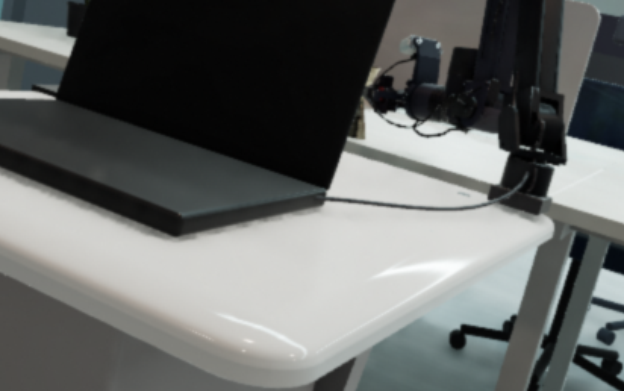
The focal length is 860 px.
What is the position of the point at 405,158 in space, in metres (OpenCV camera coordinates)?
(0.149, -0.060, 1.387)

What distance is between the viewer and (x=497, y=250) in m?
0.910

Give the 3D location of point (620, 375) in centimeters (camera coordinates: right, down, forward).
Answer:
(103.0, 60.0, 295.9)

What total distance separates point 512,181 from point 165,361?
0.541 m

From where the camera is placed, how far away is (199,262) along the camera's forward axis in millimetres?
608

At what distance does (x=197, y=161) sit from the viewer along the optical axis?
85.4 centimetres

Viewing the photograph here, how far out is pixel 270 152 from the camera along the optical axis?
899 millimetres

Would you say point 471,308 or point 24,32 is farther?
point 471,308

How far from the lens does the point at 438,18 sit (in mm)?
2046

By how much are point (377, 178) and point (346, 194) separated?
166 millimetres

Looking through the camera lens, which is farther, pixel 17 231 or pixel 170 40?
pixel 170 40

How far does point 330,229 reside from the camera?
79.6cm

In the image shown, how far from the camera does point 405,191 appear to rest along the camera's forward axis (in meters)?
1.078

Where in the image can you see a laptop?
(217, 84)

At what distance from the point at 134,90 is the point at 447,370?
1856 millimetres

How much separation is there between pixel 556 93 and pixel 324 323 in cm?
68.1

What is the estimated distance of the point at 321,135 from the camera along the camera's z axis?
879 mm

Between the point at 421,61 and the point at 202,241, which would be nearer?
the point at 202,241
